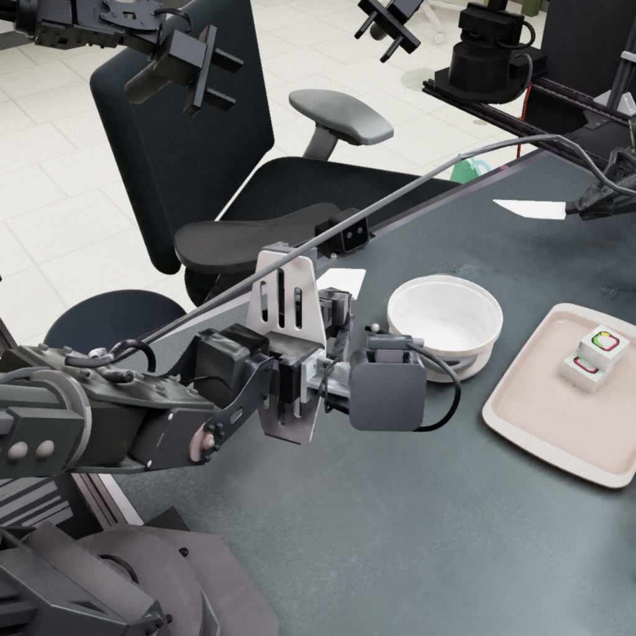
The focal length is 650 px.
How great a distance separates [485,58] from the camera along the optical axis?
1.131 metres

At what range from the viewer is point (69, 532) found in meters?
0.570

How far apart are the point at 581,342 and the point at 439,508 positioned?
0.780ft

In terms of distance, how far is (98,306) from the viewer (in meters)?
1.218

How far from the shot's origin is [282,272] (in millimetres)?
469

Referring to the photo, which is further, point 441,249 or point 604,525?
point 441,249

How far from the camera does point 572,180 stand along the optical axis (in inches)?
38.97

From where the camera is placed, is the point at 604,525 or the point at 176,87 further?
the point at 176,87

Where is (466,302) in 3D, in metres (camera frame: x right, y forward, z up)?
(0.168, 0.737, 0.017)

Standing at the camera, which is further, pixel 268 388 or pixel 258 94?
pixel 258 94

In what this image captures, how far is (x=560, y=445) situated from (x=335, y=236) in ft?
1.232

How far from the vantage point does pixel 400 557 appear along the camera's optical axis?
0.551 meters

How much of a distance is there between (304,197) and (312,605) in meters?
0.961

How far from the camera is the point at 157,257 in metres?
1.123

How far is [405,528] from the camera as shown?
570 mm

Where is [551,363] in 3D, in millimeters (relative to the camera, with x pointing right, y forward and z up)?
(254, 711, -49)

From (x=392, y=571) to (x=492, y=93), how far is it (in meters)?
0.896

